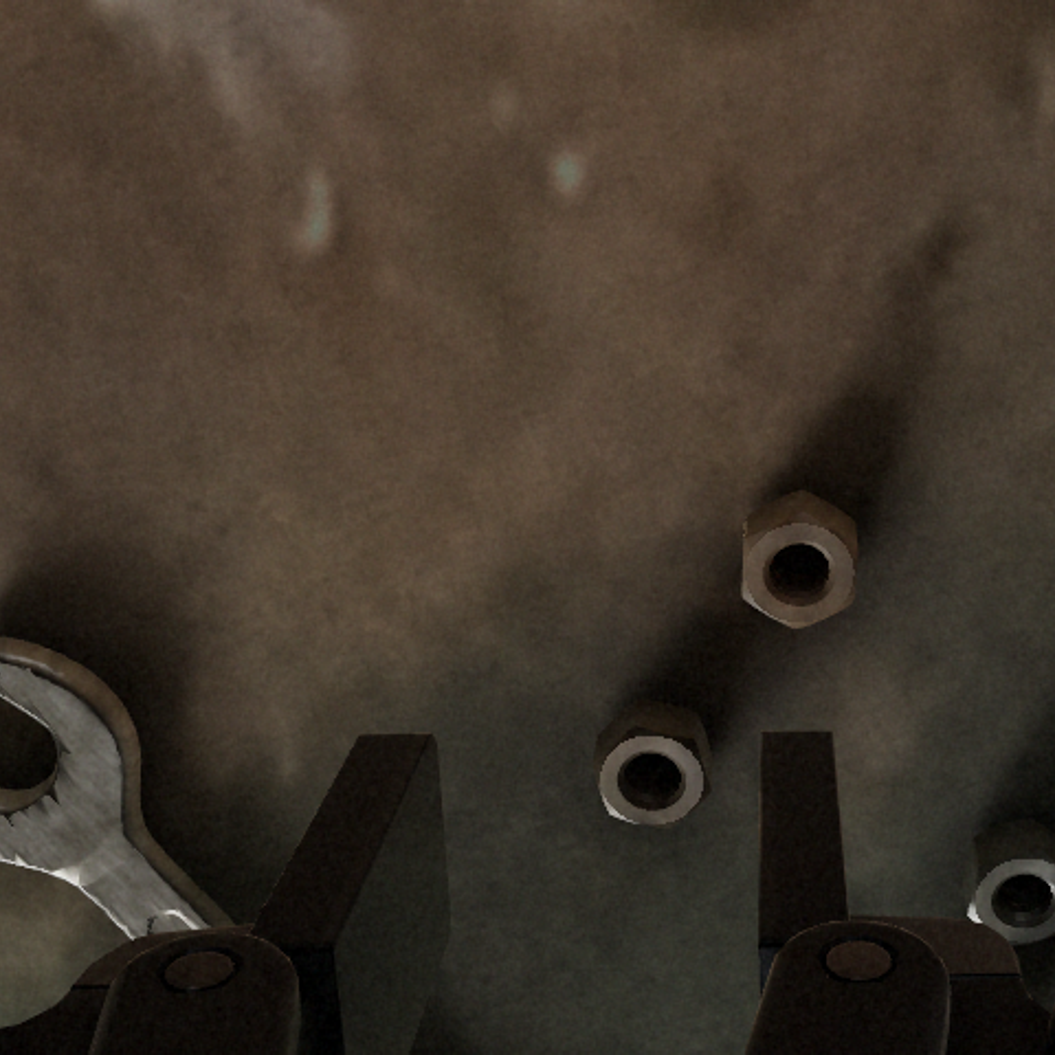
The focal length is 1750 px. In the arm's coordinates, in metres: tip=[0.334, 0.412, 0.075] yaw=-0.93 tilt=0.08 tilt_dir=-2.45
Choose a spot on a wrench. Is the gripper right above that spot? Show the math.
Wrench: pixel (86, 820)
Going straight down, the gripper lands at: (652, 530)
Error right in the picture ≈ -0.078 m
Error up in the picture ≈ -0.039 m
Picture right, in the arm's axes = (cos(yaw), sin(yaw)) = (cos(-0.93), sin(-0.93)) = (0.598, -0.802)
Picture up, in the arm's axes = (-sin(yaw), cos(yaw)) = (0.802, 0.598)
Move = error right * picture right + error up * picture up = -0.078 * (0.598, -0.802) + (-0.039) * (0.802, 0.598) = (-0.078, 0.039) m
Target = tip + move = (0.334, 0.412) + (-0.078, 0.039) = (0.256, 0.451) m
Length of the move = sqrt((-0.078)^2 + 0.039^2) = 0.087 m
Lined up (within 0.02 m)? 0.087 >= 0.02, so no
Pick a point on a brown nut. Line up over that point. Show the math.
Brown nut: pixel (838, 543)
Going straight down, the gripper lands at: (652, 530)
Error right in the picture ≈ 0.024 m
Error up in the picture ≈ 0.002 m
Picture right, in the arm's axes = (cos(yaw), sin(yaw)) = (cos(-0.93), sin(-0.93)) = (0.598, -0.802)
Picture up, in the arm's axes = (-sin(yaw), cos(yaw)) = (0.802, 0.598)
Move = error right * picture right + error up * picture up = 0.024 * (0.598, -0.802) + 0.002 * (0.802, 0.598) = (0.016, -0.018) m
Target = tip + move = (0.334, 0.412) + (0.016, -0.018) = (0.350, 0.394) m
Length of the move = sqrt(0.016^2 + (-0.018)^2) = 0.024 m
Lined up before moving (within 0.02 m)? 0.024 >= 0.02, so no
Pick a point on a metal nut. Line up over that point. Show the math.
Metal nut: pixel (990, 853)
Going straight down, the gripper lands at: (652, 530)
Error right in the picture ≈ 0.045 m
Error up in the picture ≈ -0.046 m
Picture right, in the arm's axes = (cos(yaw), sin(yaw)) = (cos(-0.93), sin(-0.93)) = (0.598, -0.802)
Picture up, in the arm's axes = (-sin(yaw), cos(yaw)) = (0.802, 0.598)
Move = error right * picture right + error up * picture up = 0.045 * (0.598, -0.802) + (-0.046) * (0.802, 0.598) = (-0.010, -0.064) m
Target = tip + move = (0.334, 0.412) + (-0.010, -0.064) = (0.324, 0.348) m
Length of the move = sqrt((-0.010)^2 + (-0.064)^2) = 0.065 m
Lined up before moving (within 0.02 m)? 0.065 >= 0.02, so no
